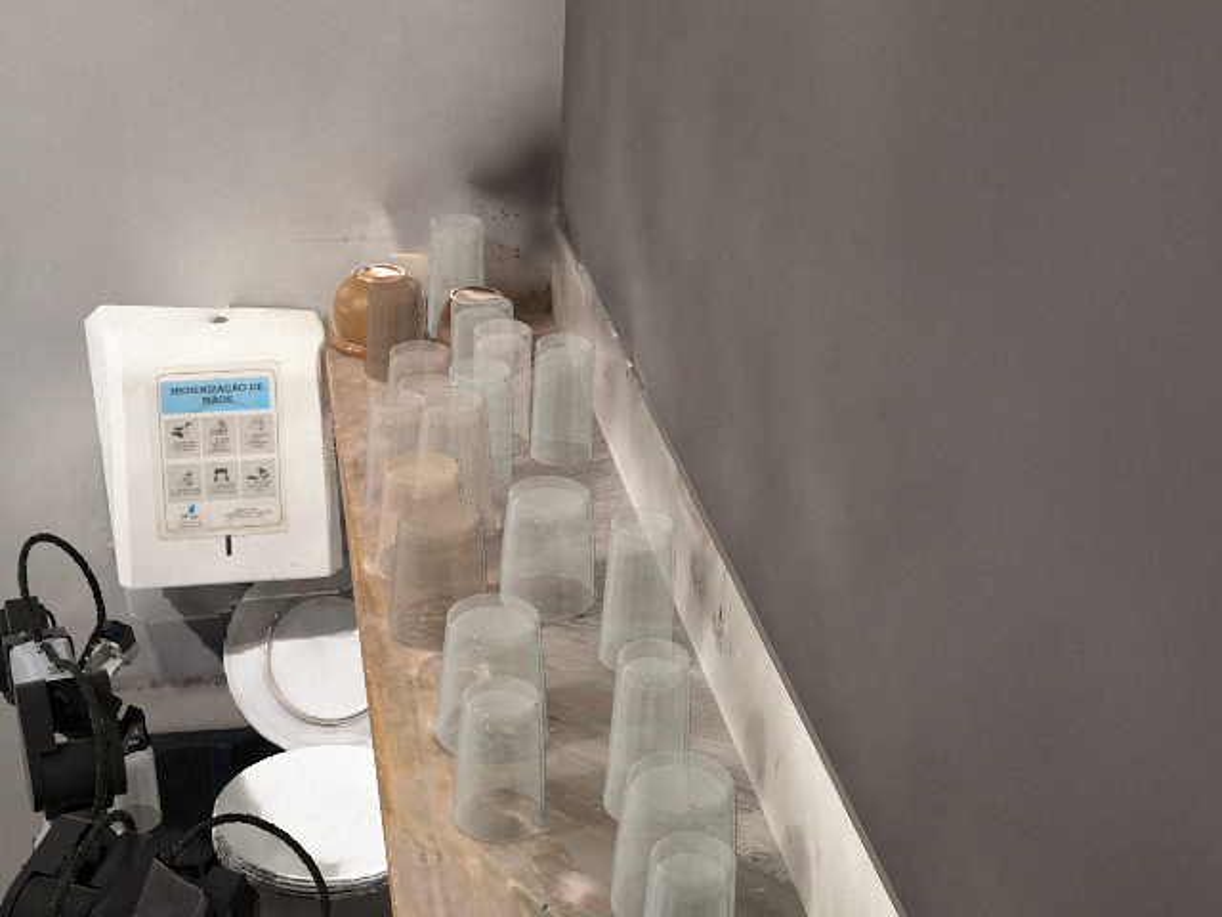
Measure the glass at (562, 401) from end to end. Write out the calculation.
True size ≈ 14.1 cm
Opposite edges: (559, 465), (567, 332)
Apparent size = sqrt((567 - 559)^2 + (465 - 332)^2) = 133 px
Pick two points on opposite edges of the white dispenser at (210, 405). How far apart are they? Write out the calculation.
True size ≈ 33.8 cm
Opposite edges: (203, 307), (224, 584)
Apparent size = sqrt((224 - 203)^2 + (584 - 307)^2) = 278 px
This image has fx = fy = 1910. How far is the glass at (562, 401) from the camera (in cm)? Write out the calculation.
Distance from the camera = focal length * true size / apparent size = 1910 * 14.1 / 133 = 202.5 cm
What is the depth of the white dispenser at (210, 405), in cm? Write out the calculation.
Distance from the camera = focal length * true size / apparent size = 1910 * 33.8 / 278 = 232.2 cm
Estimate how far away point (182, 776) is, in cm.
247.0
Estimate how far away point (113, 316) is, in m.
2.29
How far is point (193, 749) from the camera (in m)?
2.52
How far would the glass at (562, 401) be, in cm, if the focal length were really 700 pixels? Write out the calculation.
Distance from the camera = focal length * true size / apparent size = 700 * 14.1 / 133 = 74.2 cm
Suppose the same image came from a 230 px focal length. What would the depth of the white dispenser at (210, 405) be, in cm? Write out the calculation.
Distance from the camera = focal length * true size / apparent size = 230 * 33.8 / 278 = 28.0 cm
